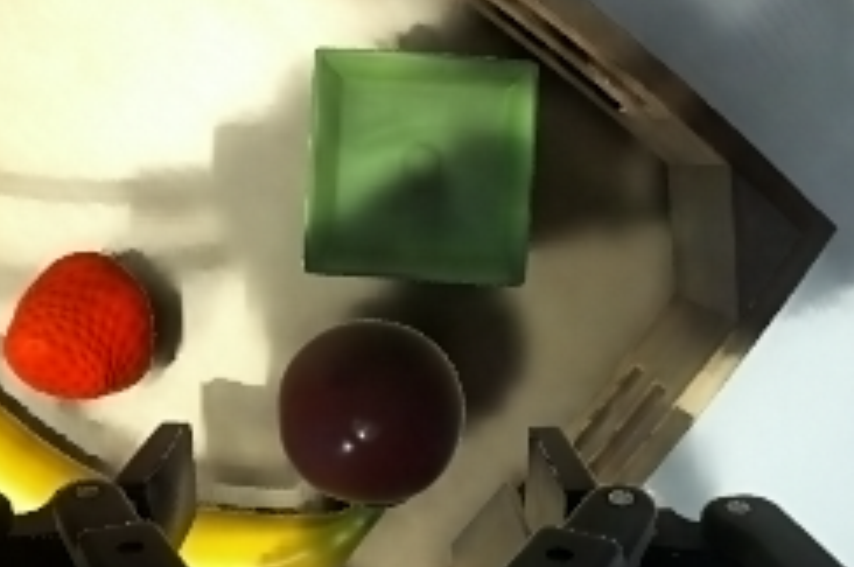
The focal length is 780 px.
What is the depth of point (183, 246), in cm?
23.8
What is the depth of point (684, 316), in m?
0.224
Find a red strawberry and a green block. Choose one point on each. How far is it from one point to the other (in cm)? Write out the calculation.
Red strawberry: at (68, 341), depth ≈ 20.0 cm
Green block: at (449, 141), depth ≈ 18.1 cm
Offset across the image ≈ 11.2 cm
Depth offset = 20.0 - 18.1 = 1.9 cm
Total distance = sqrt(offset across the image^2 + depth offset^2) = sqrt(11.2^2 + 1.9^2) = 11.4 cm
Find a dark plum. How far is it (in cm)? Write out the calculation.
Pixel: (351, 435)
Edges: (276, 411), (464, 411)
Size in pixels = 464 - 276 = 188 px
True size ≈ 5.2 cm
Depth = focal length * true size / size in pixels = 780 * 5.2 / 188 = 21.6 cm
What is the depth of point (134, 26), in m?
0.223
